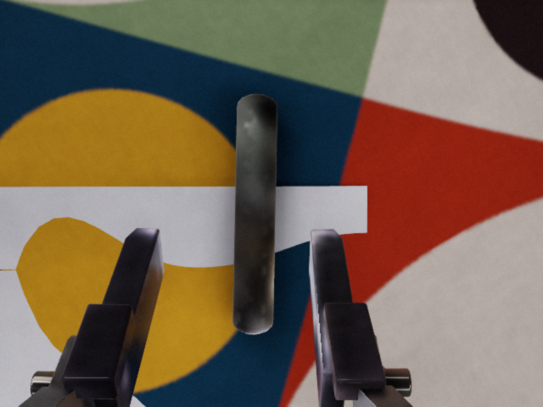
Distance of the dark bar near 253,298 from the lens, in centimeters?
That's 21.6 centimeters.
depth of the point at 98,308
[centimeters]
Roughly 14.1 centimeters.
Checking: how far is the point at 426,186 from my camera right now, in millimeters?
I'd say 233 millimeters.
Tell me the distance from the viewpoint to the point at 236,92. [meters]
About 0.236 meters from the camera.
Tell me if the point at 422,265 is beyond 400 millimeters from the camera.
no
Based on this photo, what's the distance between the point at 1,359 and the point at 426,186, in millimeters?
Straight line: 183 millimeters.
